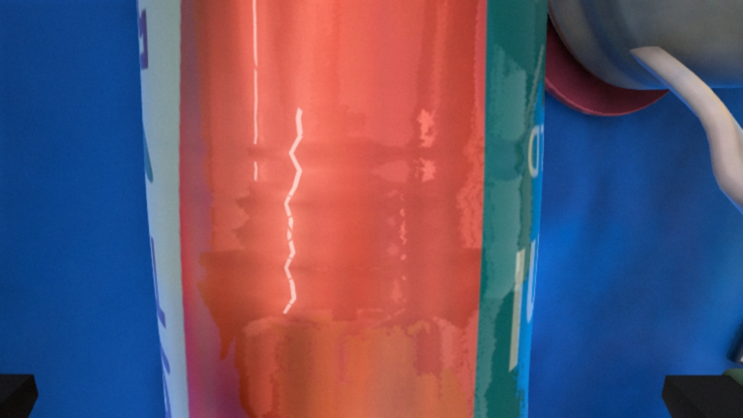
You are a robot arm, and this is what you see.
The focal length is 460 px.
Input: To point the jaws dead-on at the point at <705, 1>, how much should they move horizontally and vertically in the gripper frame, in inches?
Output: 2.6 inches right / 2.3 inches up.
Input: In gripper terms, how much left/right and up/down until the tool tip points at the point at <649, 77>, in inches?
Output: 2.9 inches right / 1.7 inches up.
Input: State whether the point at <614, 55> appears left or right of the gripper.
Output: Right.
Input: For this image, determine the depth of the point at <614, 55>. Answer in inches.
Output: Roughly 4.5 inches.
Input: What's the distance to the point at <705, 1> from the camera position, in inches?
Output: Roughly 3.4 inches.
